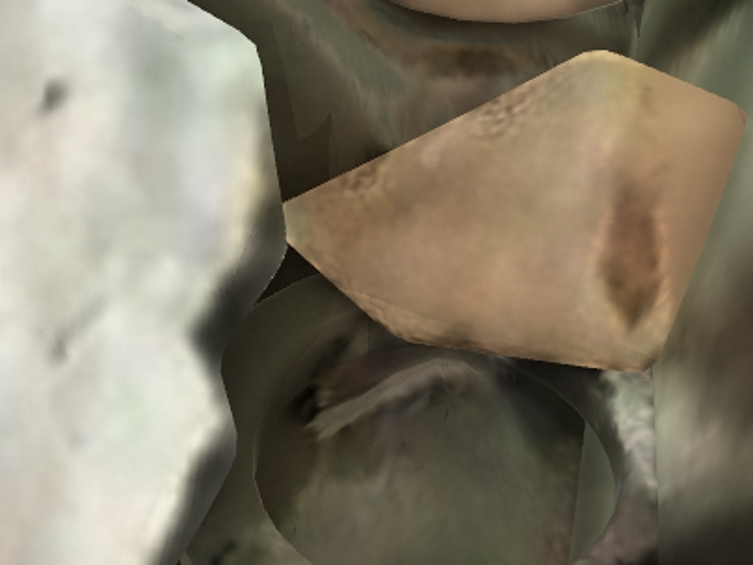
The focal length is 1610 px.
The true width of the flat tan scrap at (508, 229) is 4.9 centimeters.
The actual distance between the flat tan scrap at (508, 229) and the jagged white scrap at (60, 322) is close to 6.6 centimeters.
